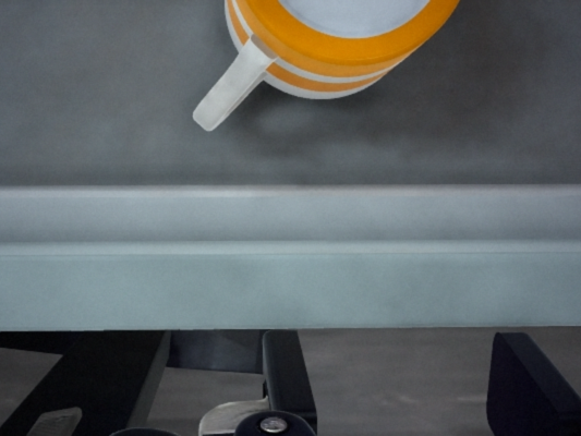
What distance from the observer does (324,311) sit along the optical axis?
0.180m

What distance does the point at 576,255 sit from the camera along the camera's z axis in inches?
7.20

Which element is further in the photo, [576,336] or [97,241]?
[576,336]

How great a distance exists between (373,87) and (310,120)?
0.088ft

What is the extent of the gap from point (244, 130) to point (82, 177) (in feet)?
0.208

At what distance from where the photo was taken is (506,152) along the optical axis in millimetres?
303

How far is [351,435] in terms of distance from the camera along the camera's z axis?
103.7cm

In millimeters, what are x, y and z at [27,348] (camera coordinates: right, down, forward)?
(-307, 152, 914)

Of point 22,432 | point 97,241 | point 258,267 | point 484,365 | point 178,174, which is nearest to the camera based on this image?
point 258,267

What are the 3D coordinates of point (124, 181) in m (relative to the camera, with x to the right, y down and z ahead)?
(-0.062, -0.014, 0.294)

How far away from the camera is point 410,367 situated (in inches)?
40.77

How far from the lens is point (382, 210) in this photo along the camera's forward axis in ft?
0.681

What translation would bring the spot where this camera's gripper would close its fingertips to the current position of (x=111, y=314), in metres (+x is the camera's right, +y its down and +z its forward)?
(-0.062, -0.011, 0.007)

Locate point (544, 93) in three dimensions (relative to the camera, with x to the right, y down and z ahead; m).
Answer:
(0.097, -0.047, 0.302)

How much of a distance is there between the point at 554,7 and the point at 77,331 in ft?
2.422

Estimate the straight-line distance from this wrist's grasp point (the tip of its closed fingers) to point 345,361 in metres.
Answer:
0.874

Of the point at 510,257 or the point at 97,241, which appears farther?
the point at 97,241

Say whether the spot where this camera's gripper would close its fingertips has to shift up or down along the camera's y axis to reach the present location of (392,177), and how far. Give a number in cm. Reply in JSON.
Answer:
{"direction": "up", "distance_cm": 4.8}

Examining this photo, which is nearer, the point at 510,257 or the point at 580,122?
the point at 510,257

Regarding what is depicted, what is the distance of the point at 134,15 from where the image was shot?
29.0 cm

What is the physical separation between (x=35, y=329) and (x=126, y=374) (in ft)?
1.621

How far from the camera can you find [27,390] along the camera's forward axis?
1.004 meters

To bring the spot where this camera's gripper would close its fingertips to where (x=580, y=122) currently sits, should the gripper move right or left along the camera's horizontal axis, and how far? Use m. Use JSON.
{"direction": "right", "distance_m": 0.089}

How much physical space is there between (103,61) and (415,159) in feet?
0.403

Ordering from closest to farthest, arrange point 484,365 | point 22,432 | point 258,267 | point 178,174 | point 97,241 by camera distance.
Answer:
point 258,267, point 97,241, point 178,174, point 22,432, point 484,365

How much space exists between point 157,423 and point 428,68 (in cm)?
82.1

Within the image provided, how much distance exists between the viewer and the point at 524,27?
0.983 feet
